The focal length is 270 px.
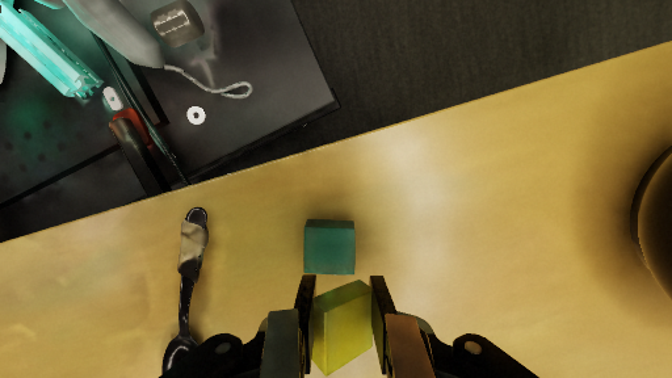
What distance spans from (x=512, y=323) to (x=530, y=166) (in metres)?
0.125

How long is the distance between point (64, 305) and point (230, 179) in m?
0.179

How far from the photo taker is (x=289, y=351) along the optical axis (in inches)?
2.83

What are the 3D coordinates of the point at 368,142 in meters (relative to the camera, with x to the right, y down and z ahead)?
(0.023, -0.034, 0.191)

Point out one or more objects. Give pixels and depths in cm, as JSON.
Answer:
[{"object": "yellow block", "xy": [349, 319], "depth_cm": 11.8}, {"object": "black spoon", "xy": [193, 232], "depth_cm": 19.8}, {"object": "teal block", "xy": [334, 236], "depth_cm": 17.7}]

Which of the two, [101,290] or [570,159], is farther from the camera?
[101,290]

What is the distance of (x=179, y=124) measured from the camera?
0.278m

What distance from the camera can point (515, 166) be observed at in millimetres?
191

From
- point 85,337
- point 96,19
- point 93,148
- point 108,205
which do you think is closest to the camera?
point 96,19

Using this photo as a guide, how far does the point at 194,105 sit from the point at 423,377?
0.979ft

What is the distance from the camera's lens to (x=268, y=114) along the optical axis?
273 mm

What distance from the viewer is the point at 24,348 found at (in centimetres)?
22.7

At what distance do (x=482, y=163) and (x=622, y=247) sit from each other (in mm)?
125

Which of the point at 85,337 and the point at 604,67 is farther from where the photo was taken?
the point at 85,337

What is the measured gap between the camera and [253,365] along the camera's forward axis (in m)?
0.083

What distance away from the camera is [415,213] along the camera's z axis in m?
0.199

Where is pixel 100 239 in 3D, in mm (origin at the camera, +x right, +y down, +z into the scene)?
(-185, 40, 209)

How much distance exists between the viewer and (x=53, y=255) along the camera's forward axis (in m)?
0.212
